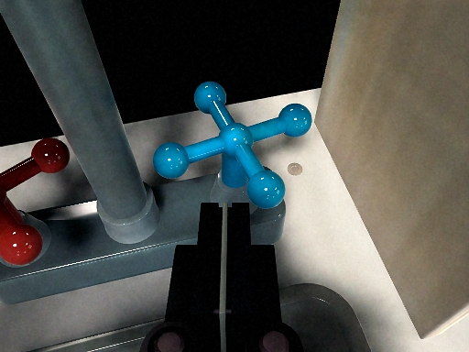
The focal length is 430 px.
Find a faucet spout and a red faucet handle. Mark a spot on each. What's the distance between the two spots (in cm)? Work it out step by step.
Faucet spout: at (38, 30), depth ≈ 9.4 cm
Red faucet handle: at (50, 154), depth ≈ 14.8 cm
Difference in the image plane ≈ 3.2 cm
Depth difference = 14.8 - 9.4 = 5.4 cm
Total distance = sqrt(difference in the image plane^2 + depth difference^2) = sqrt(3.2^2 + 5.4^2) = 6.3 cm
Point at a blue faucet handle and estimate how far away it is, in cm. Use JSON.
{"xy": [260, 182], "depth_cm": 13.7}
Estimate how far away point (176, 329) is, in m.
0.096
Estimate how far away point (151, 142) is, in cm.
23.1
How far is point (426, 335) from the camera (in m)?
0.167
